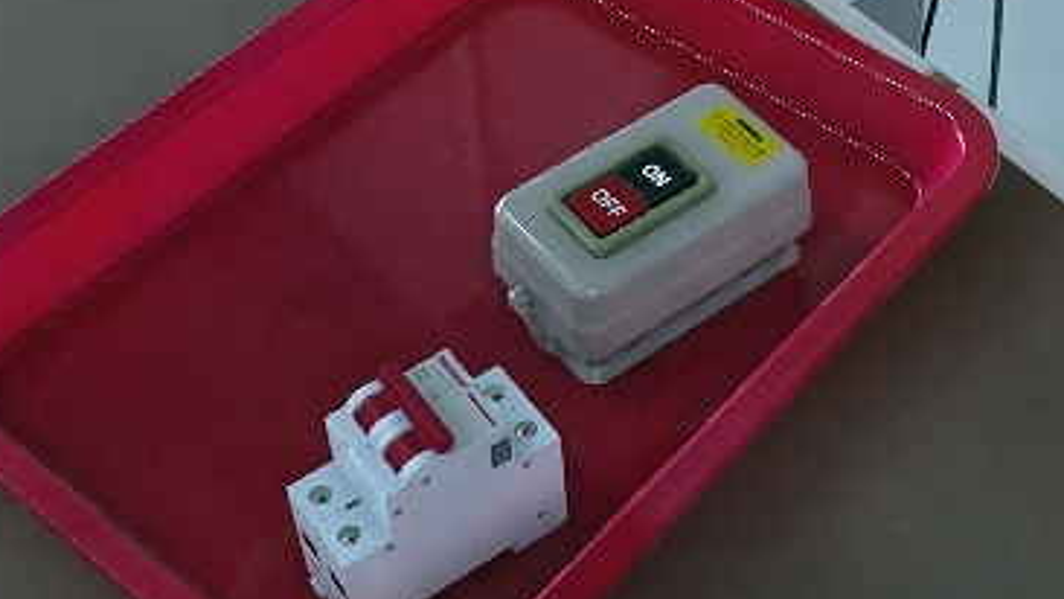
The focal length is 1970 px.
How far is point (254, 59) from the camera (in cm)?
75.6
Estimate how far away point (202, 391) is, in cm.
68.2
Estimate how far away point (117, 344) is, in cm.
69.7
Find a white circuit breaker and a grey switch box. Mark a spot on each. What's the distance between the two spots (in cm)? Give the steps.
White circuit breaker: at (472, 484), depth ≈ 59.8 cm
Grey switch box: at (693, 234), depth ≈ 66.9 cm
Offset across the image ≈ 9.5 cm
Depth offset = 66.9 − 59.8 = 7.1 cm
Distance = √(offset across the image² + depth offset²) = √(9.5² + 7.1²) = 11.9 cm
